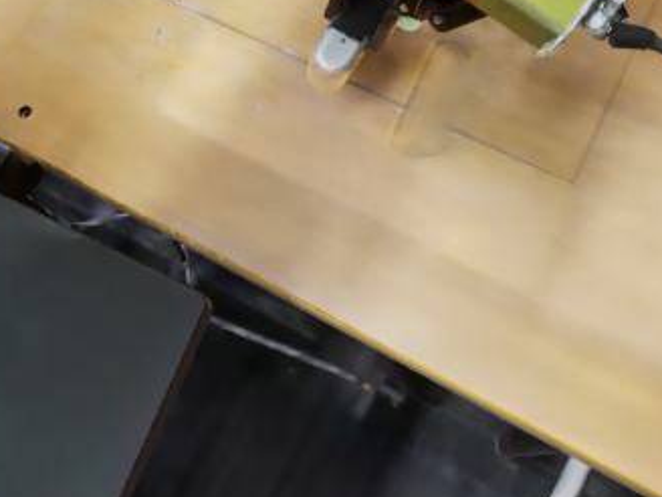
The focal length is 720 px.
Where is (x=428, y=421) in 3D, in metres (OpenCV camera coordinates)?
(0.151, 0.269, 1.136)

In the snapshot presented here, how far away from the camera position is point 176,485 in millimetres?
1123

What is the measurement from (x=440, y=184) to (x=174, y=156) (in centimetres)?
17.1

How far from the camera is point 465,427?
113.2 centimetres

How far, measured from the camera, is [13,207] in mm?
379

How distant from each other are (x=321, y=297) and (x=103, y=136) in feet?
0.596

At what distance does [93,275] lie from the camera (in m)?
0.366

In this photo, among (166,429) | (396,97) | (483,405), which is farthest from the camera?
(166,429)

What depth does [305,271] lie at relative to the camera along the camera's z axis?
43.6 centimetres

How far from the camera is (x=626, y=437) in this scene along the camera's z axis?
1.316 ft

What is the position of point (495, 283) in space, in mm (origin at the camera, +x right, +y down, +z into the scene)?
(96, 21, 429)

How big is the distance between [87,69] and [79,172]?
7.6 centimetres

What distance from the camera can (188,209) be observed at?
0.451 m

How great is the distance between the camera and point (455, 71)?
47.1cm

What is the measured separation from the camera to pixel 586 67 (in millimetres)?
468

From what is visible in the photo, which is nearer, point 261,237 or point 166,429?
point 261,237

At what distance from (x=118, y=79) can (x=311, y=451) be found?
0.787m

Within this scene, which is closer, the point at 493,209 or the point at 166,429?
the point at 493,209

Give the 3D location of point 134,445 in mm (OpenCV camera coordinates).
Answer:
(-94, 94, 340)

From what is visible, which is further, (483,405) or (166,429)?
(166,429)

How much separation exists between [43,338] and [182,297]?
0.073 m

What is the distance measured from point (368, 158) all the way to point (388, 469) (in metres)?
0.774

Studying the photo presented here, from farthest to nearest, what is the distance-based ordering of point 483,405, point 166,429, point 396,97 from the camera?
point 166,429
point 396,97
point 483,405
